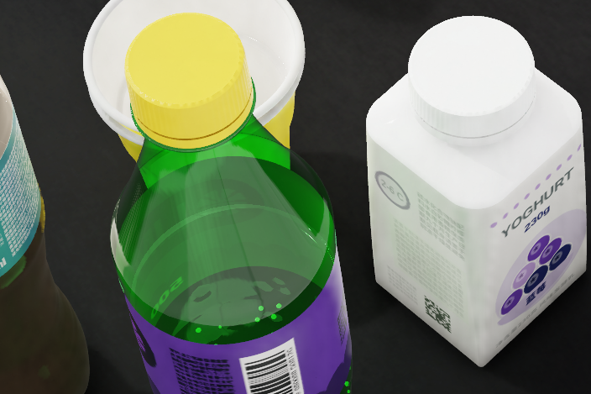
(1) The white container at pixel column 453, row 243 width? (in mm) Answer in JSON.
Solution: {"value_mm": 71}
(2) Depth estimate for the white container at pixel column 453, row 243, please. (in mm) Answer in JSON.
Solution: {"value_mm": 724}
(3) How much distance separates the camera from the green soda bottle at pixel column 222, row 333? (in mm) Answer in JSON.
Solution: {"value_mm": 605}
